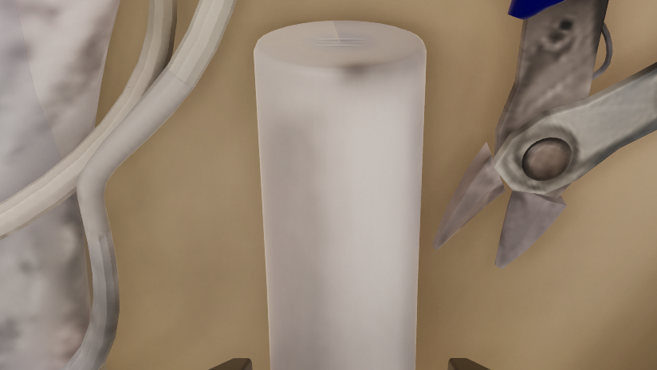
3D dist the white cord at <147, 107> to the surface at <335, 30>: 3.6 cm
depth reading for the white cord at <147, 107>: 14.0 cm
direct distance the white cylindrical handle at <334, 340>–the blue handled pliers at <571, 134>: 5.9 cm
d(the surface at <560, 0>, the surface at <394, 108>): 3.4 cm
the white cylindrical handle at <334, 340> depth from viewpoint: 14.5 cm
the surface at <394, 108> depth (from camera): 12.8 cm
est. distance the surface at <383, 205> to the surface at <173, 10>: 5.1 cm
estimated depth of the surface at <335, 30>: 14.1 cm
